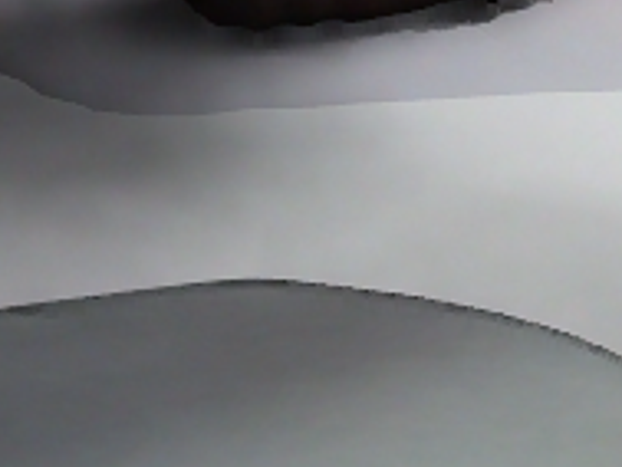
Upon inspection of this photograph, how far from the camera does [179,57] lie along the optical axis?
808 mm

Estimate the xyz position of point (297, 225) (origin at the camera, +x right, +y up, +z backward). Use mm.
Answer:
(-2, 1, -738)

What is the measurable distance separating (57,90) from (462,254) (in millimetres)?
114

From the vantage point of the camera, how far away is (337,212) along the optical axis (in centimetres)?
73.9

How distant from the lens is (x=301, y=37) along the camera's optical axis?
32.03 inches

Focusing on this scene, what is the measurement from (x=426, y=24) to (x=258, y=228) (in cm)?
9.3

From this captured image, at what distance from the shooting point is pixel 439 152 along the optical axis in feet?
2.481

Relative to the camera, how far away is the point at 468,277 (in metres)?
0.716

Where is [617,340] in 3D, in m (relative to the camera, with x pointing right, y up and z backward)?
(0.051, -0.018, -0.689)

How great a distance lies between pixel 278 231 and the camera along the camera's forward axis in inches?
29.03

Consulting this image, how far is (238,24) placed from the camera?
81.2 centimetres

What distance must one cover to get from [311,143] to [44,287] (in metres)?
0.066

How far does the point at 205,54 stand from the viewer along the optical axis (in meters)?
0.809

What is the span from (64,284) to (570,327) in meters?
0.093

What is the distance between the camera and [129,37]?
81.9 centimetres

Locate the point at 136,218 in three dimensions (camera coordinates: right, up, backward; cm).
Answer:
(-3.1, 0.3, -74.3)
